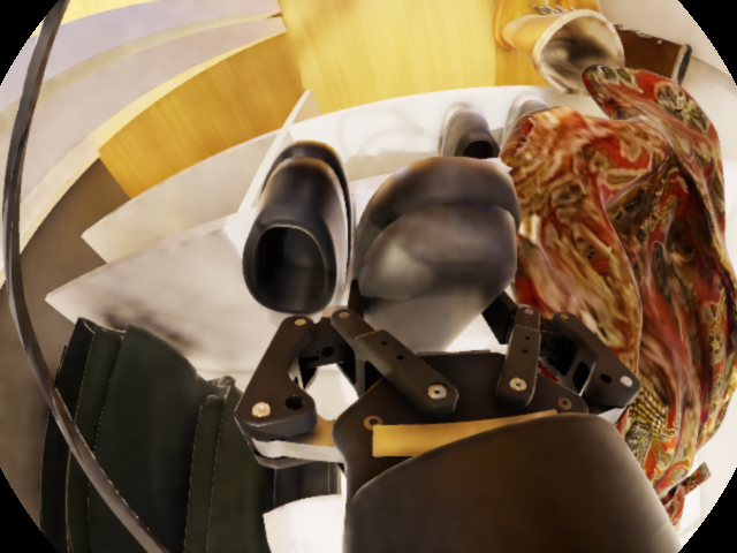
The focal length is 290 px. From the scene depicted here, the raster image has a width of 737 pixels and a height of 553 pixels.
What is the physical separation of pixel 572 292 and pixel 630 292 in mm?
45

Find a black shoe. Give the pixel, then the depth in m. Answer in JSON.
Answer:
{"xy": [422, 288], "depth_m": 0.115}

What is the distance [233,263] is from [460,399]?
10.48 inches

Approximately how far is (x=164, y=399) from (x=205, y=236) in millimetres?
286

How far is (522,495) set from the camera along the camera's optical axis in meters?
0.028

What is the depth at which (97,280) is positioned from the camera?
30.3 cm

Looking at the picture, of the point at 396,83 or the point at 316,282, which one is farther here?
the point at 396,83

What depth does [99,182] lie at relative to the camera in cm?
55.6

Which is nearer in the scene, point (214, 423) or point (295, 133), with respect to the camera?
point (214, 423)

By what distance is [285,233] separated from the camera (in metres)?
0.208

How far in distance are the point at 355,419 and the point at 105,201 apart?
38.58 inches

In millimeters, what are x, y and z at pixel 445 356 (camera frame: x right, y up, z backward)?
(27, -29, -97)

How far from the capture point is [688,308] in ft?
0.487

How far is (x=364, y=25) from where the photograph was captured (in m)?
0.397

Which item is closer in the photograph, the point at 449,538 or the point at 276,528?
the point at 449,538

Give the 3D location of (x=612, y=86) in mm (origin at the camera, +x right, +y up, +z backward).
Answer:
(288, 224, -196)

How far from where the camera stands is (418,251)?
0.098m

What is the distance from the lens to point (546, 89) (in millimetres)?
293
